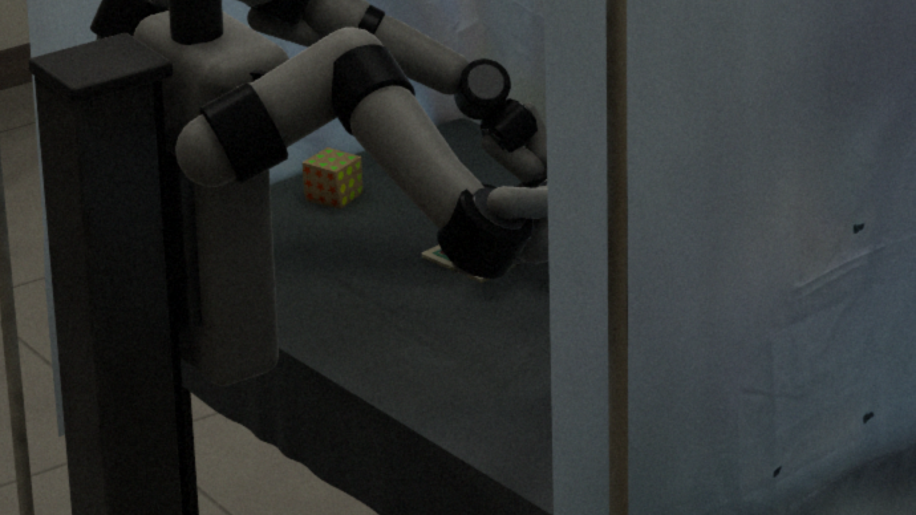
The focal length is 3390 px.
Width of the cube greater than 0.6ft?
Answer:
No
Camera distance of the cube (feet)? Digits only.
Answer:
14.7
